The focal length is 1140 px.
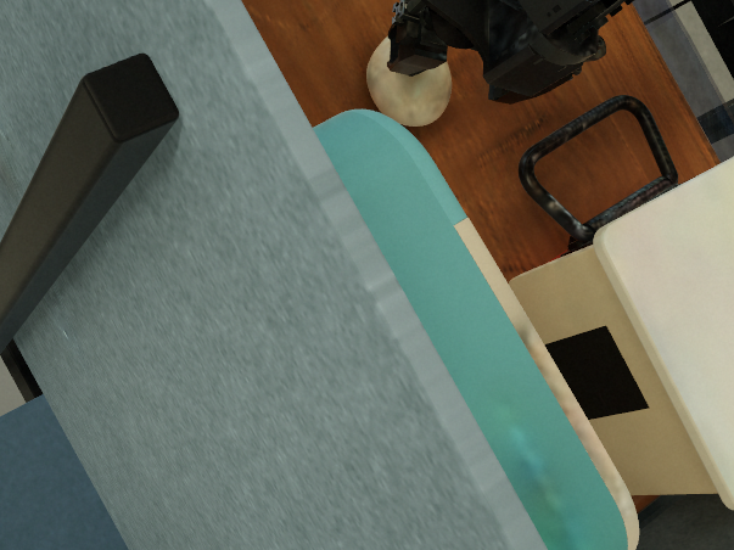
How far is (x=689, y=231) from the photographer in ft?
1.811

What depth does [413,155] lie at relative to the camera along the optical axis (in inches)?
17.37

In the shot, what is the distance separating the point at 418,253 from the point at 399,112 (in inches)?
6.99

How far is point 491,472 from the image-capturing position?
0.890 ft

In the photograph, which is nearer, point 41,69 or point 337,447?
point 337,447

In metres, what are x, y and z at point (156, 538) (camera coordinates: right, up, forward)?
(-0.102, -0.128, 0.556)

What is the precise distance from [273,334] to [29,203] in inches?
4.66

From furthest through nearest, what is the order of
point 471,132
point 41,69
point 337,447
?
point 471,132 > point 41,69 > point 337,447

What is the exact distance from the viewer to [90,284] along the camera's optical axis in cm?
45.4

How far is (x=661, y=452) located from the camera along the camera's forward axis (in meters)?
0.572

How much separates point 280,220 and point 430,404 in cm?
6.1

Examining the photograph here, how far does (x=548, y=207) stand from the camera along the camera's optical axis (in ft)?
1.949

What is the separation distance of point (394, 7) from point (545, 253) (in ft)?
0.598

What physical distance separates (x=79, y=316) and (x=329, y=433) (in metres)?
0.199

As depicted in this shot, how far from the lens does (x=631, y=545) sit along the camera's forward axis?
1.475 feet

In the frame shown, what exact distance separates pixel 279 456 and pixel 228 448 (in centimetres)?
4.4

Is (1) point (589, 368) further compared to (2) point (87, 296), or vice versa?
(1) point (589, 368)

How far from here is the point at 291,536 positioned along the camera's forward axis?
39.3 cm

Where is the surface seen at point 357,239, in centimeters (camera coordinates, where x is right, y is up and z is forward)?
(-0.2, 0.9, 27.2)

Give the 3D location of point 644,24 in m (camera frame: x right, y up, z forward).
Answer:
(0.172, 0.155, 0.710)

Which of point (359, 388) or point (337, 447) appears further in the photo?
point (337, 447)

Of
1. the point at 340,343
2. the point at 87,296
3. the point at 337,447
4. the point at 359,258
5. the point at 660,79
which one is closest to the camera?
the point at 359,258

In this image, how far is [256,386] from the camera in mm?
357
